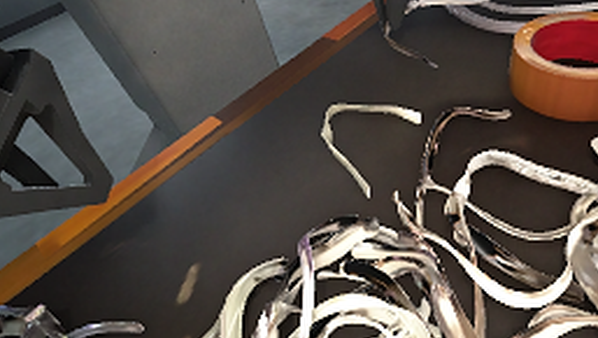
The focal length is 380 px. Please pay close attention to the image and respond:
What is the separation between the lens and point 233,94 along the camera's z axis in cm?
56.4

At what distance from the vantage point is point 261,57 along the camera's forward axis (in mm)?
569

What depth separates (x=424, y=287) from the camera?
0.200 metres

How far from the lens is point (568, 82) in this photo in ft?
0.818

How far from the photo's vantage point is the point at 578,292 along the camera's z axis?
0.193 m

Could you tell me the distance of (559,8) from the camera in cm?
36.7

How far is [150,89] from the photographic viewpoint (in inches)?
19.44
